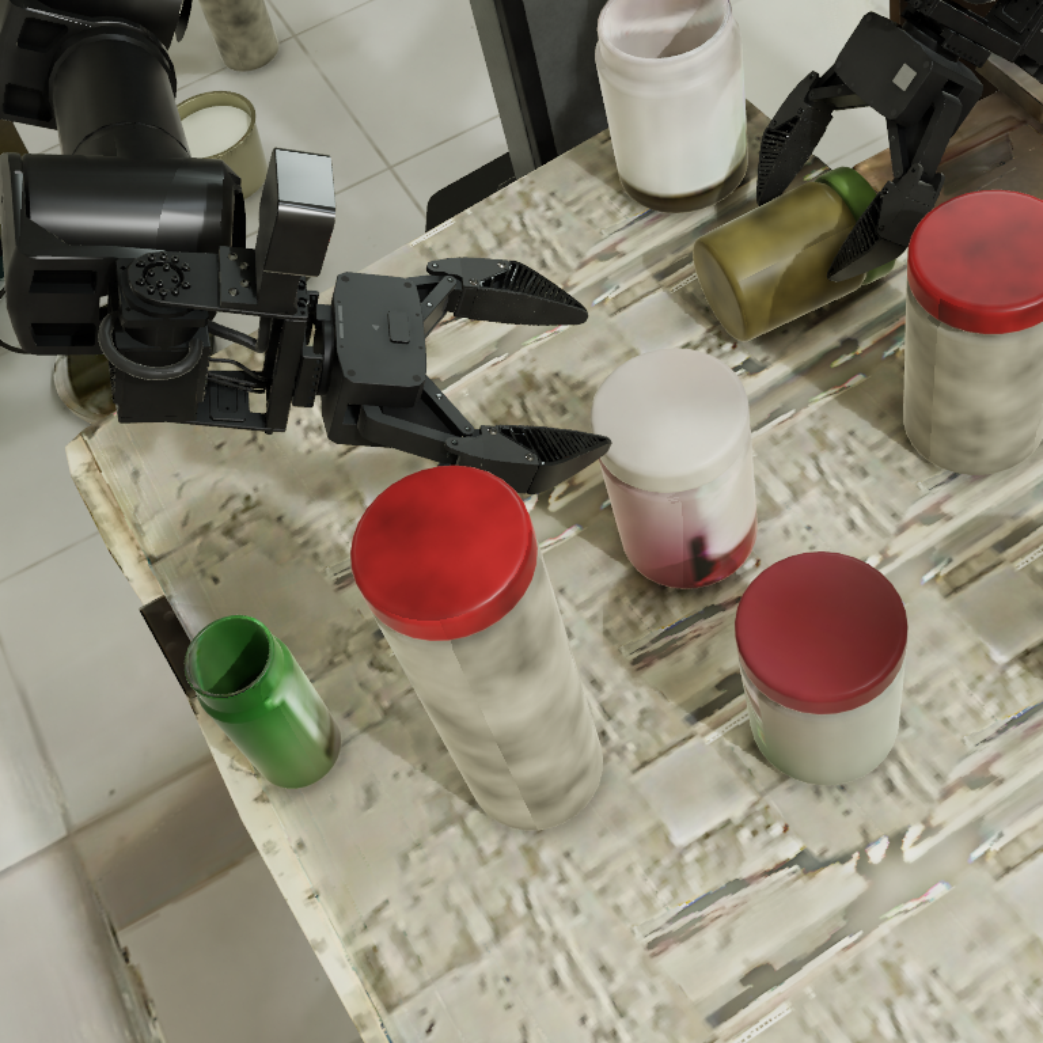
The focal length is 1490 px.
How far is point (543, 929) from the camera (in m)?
0.868
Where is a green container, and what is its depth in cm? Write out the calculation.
Position in the image: (235, 694)
Edges: (226, 734), (301, 668)
Size in the image = sqrt((301 - 226)**2 + (734 - 668)**2) = 100 px
Physical size ~ 5.8 cm
Distance = focal length * physical size / size in the image = 1490 * 5.8 / 100 = 86.4 cm
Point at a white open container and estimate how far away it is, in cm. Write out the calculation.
Position in the image: (696, 133)
Edges: (606, 108), (745, 101)
Size in the image = sqrt((745 - 606)**2 + (108 - 101)**2) = 139 px
Physical size ~ 10.2 cm
Distance = focal length * physical size / size in the image = 1490 * 10.2 / 139 = 109.3 cm
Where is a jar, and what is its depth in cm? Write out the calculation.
Position in the image: (523, 759)
Edges: (406, 675), (563, 623)
Size in the image = sqrt((563 - 406)**2 + (675 - 623)**2) = 165 px
Physical size ~ 8.5 cm
Distance = focal length * physical size / size in the image = 1490 * 8.5 / 165 = 76.8 cm
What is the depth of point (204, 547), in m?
1.061
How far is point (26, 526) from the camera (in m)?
2.092
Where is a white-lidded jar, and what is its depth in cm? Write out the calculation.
Position in the image: (687, 511)
Edges: (605, 487), (752, 450)
Size in the image = sqrt((752 - 605)**2 + (487 - 450)**2) = 152 px
Physical size ~ 9.0 cm
Distance = focal length * physical size / size in the image = 1490 * 9.0 / 152 = 88.2 cm
